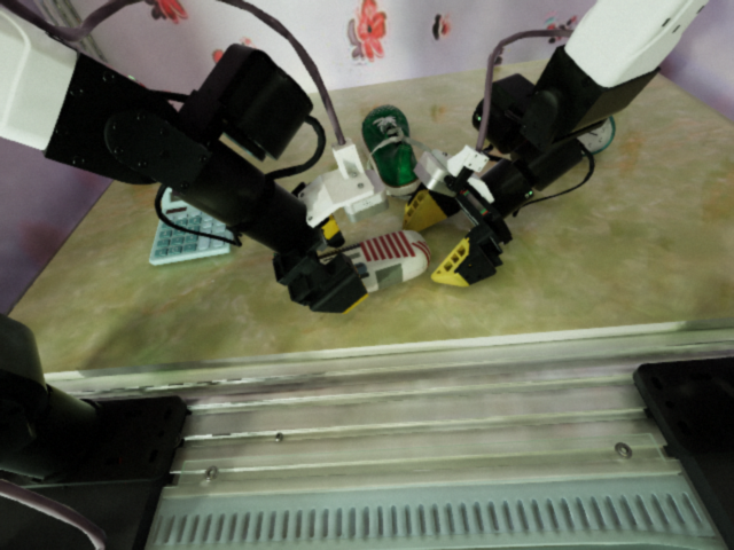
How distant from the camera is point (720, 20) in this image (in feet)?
1.971

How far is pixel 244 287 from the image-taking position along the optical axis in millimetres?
443

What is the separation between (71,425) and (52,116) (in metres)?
0.252

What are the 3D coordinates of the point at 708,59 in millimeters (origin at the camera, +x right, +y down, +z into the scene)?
(635, -402, 630)

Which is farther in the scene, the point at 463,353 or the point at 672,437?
the point at 463,353

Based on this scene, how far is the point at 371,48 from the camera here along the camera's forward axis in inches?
30.06

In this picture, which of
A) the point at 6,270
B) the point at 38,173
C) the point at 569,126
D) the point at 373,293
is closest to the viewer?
the point at 569,126

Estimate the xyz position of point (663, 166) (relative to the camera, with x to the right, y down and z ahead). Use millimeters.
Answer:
(433, -158, 495)

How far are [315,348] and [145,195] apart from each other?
48.7 centimetres

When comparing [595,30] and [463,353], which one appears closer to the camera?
[595,30]

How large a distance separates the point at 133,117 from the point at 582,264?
44.6 cm

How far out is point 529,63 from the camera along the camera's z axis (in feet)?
2.567

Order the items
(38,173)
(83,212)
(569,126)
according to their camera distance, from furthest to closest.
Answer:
(83,212) → (38,173) → (569,126)

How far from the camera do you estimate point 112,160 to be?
7.87 inches

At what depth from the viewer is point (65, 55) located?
167 millimetres

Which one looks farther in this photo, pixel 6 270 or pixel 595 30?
pixel 6 270

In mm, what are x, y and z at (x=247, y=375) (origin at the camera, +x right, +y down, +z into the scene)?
(-135, 113, 382)

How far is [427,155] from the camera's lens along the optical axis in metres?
0.348

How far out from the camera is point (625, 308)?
0.357m

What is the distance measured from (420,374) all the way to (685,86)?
2.710 feet

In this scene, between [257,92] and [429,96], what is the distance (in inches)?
23.19

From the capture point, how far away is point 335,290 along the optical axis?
1.054ft

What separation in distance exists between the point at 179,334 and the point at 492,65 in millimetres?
442
